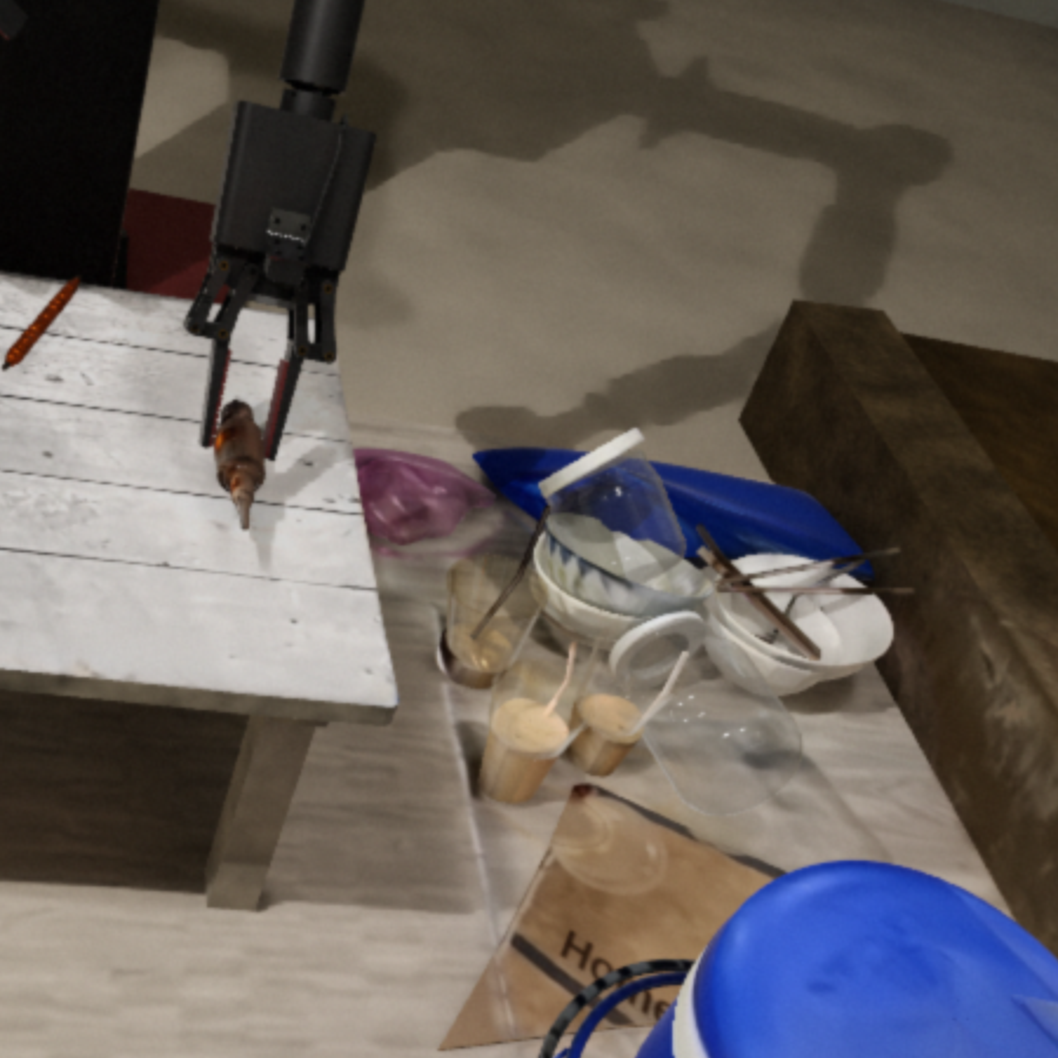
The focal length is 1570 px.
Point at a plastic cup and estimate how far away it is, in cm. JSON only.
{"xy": [520, 701], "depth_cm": 136.3}
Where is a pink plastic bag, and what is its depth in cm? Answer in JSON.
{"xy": [400, 492], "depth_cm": 160.0}
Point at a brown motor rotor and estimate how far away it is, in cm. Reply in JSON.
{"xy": [243, 461], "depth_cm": 107.4}
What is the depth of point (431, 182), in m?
2.297
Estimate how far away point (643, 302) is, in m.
2.171
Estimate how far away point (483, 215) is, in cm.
225.6
